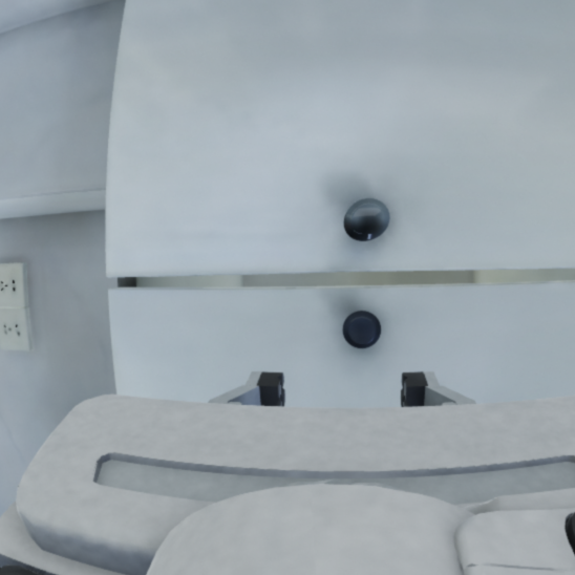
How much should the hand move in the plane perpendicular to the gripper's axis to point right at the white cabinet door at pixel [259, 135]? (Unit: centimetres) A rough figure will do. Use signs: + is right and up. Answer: (-6, +12)
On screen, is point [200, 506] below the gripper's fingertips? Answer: yes
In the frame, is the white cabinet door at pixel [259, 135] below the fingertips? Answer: no
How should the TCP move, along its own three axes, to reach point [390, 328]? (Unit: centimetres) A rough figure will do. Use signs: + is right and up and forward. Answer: (+3, -1, +11)
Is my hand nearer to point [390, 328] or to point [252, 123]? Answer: point [390, 328]
